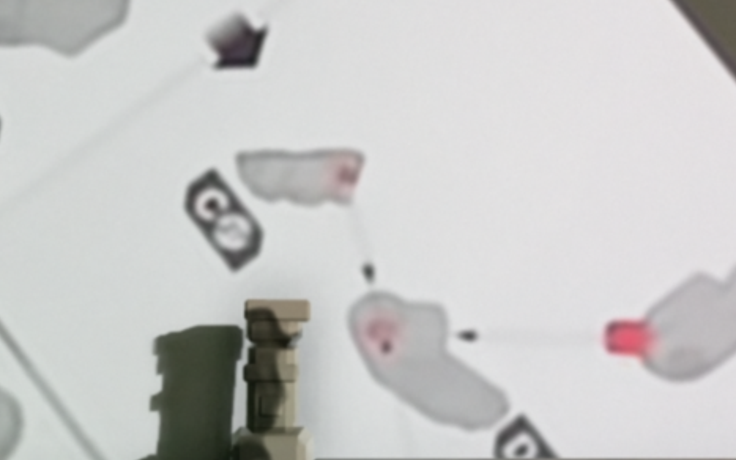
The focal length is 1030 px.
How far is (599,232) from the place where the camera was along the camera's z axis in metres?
0.115

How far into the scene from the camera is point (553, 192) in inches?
4.53

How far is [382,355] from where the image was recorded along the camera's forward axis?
11.4 centimetres

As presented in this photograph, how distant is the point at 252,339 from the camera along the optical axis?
0.327 feet

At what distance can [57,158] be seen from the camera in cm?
11.5

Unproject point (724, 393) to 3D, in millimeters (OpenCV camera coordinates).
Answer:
(39, 18, 114)

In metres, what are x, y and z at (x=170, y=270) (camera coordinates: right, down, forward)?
(-0.022, 0.004, 0.115)

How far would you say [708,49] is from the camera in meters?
0.116

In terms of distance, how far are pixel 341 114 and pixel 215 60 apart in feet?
0.051

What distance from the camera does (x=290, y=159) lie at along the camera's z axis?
0.377 ft

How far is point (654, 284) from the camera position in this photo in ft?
0.376

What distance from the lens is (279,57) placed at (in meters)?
0.115

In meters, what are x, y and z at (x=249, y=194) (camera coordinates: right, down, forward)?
(-0.013, -0.004, 0.115)
